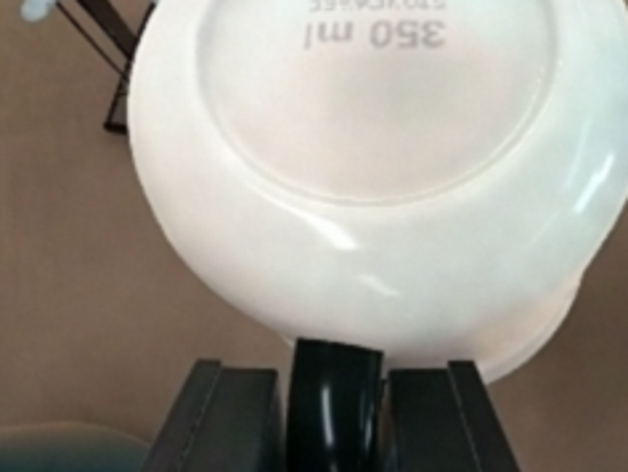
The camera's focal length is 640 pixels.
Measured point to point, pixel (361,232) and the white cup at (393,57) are 2.8 cm apart.
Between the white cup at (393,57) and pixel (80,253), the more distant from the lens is pixel (80,253).
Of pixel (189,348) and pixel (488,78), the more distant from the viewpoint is pixel (189,348).
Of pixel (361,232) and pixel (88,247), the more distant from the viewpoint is pixel (88,247).
